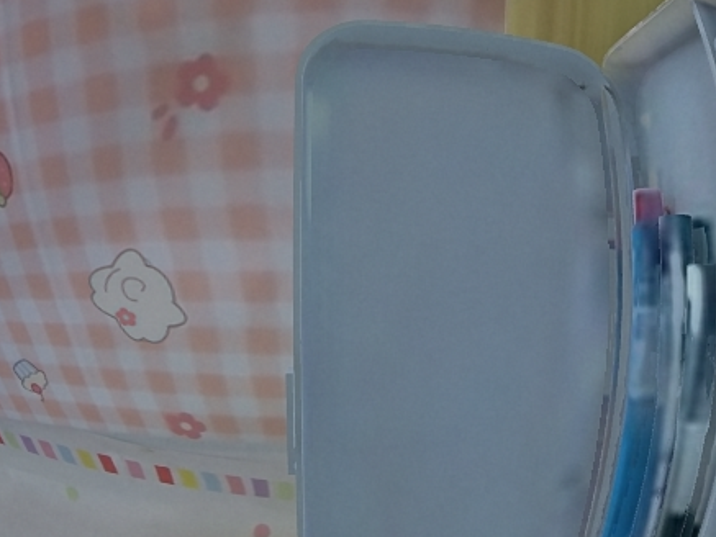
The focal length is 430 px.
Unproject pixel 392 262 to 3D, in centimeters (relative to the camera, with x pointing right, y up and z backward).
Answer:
(0.9, 0.1, -11.1)

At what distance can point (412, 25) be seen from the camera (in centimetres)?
10.4

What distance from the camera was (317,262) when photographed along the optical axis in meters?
0.109

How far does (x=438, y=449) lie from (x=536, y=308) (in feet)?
0.155

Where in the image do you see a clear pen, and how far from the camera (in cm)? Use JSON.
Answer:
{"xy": [700, 277], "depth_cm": 8.1}

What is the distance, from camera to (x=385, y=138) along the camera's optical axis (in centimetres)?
11.2

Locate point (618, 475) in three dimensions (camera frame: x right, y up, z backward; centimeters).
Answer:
(7.8, -5.8, -10.1)

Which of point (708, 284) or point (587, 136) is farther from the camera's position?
point (587, 136)

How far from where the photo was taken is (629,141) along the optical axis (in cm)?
11.3

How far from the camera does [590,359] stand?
0.115 m

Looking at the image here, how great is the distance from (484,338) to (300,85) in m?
0.080

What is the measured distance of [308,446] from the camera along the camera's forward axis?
4.14 inches

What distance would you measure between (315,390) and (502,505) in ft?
0.220

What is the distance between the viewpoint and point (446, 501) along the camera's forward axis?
11.0 cm

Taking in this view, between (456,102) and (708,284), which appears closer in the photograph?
(708,284)

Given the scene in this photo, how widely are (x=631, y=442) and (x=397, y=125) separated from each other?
0.361 feet

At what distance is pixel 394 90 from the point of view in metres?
0.113
